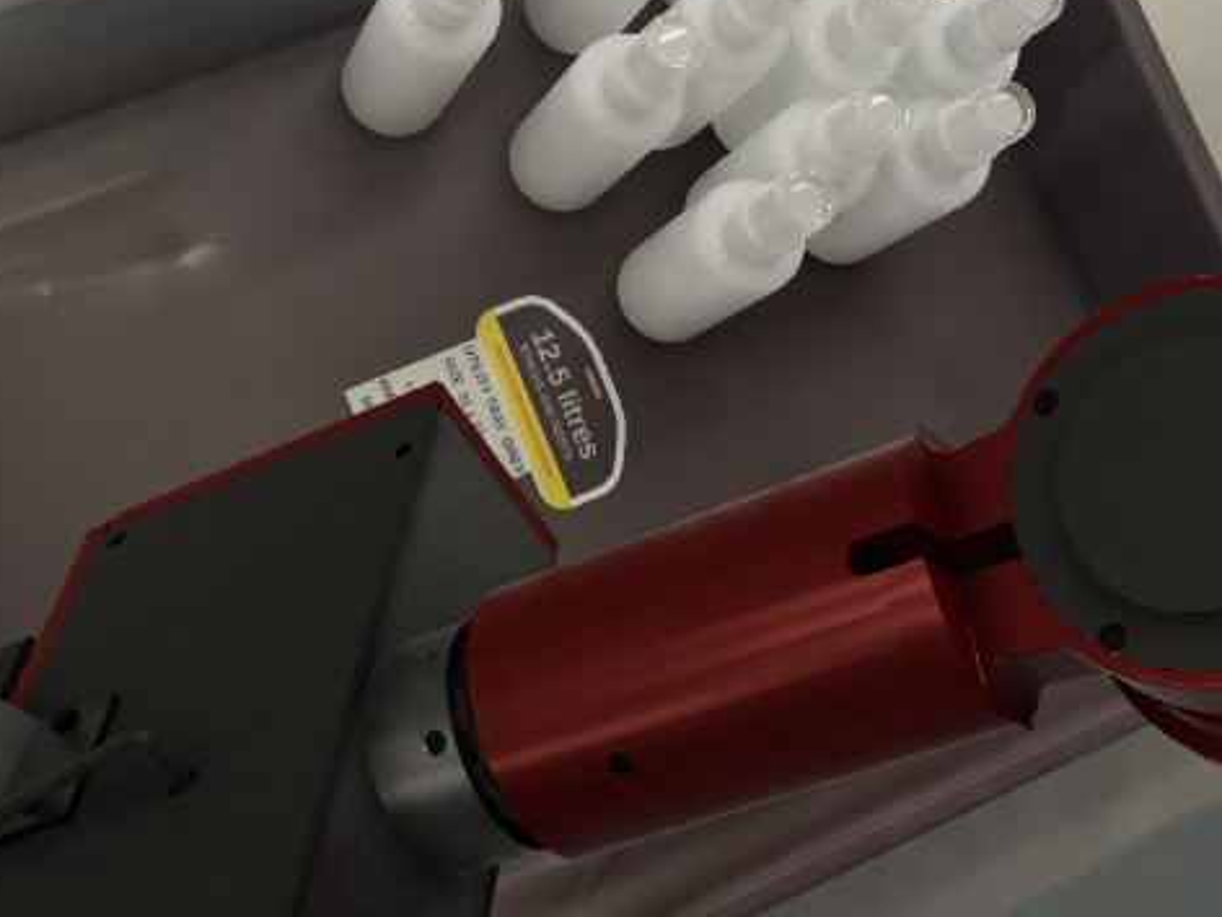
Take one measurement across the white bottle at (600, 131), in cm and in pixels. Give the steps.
Actual size ≈ 3.8 cm
Edges: (554, 85), (634, 165)
Size in the image = sqrt((634 - 554)^2 + (165 - 85)^2) = 113 px
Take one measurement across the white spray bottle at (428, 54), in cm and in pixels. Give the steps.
Actual size ≈ 3.9 cm
Edges: (367, 15), (464, 77)
Size in the image = sqrt((464 - 367)^2 + (77 - 15)^2) = 115 px
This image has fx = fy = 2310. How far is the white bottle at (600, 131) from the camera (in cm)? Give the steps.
Depth = focal length * actual size / size in the image = 2310 * 3.8 / 113 = 77.7 cm
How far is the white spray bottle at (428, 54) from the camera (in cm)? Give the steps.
Depth = focal length * actual size / size in the image = 2310 * 3.9 / 115 = 78.3 cm
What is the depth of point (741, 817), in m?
0.797
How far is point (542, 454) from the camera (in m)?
0.831
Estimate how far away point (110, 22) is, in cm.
77.4
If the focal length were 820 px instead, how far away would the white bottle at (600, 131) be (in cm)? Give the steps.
Depth = focal length * actual size / size in the image = 820 * 3.8 / 113 = 27.6 cm
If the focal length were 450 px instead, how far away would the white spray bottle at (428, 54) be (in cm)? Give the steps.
Depth = focal length * actual size / size in the image = 450 * 3.9 / 115 = 15.3 cm
